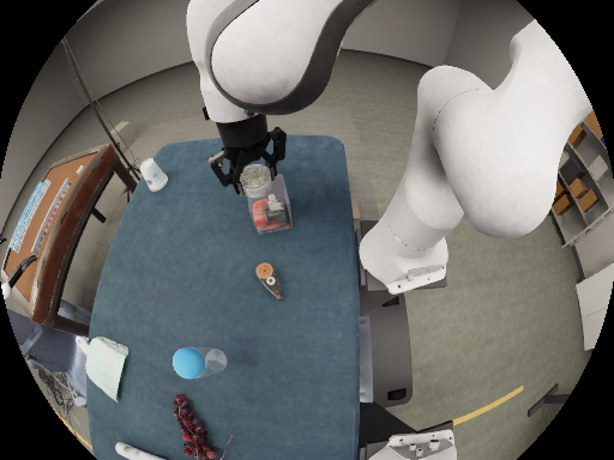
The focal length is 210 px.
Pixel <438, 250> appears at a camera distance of three hundred fifty-nine millimetres.
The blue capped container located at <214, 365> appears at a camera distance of two hundred eighty millimetres.
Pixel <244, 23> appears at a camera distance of eighty millimetres.
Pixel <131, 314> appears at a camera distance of three hundred seventy-one millimetres.
